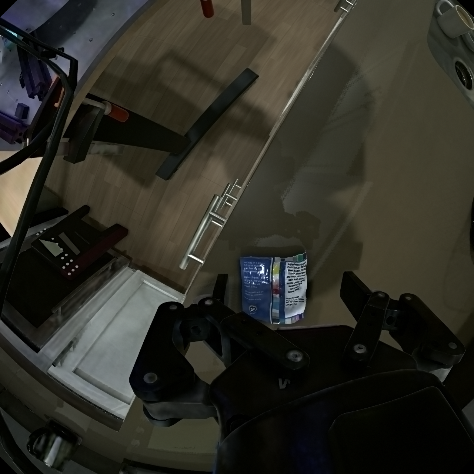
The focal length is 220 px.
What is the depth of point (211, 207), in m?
0.309
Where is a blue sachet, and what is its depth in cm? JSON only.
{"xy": [263, 293], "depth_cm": 20.4}
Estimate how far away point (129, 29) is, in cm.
15.3
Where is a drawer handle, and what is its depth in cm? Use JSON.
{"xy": [194, 240], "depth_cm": 32.5}
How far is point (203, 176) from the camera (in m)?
1.069
